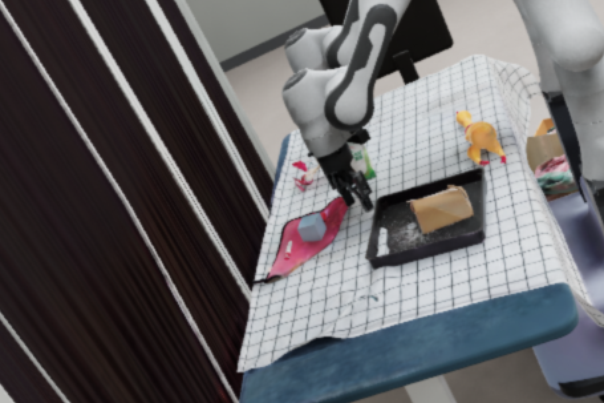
What depth does the camera see the orange rubber chicken at in centimeters? Just the number.
Answer:
224
How broad is the brown paper container in centimeters? Just the number.
Answer:
8
From end to end, how long is the brown paper container in centimeters? Just the number.
Answer:
13
Can you measure the orange rubber chicken near (478, 133) to the black tray near (396, 221) in centimeters? Just the number.
Answer:
31
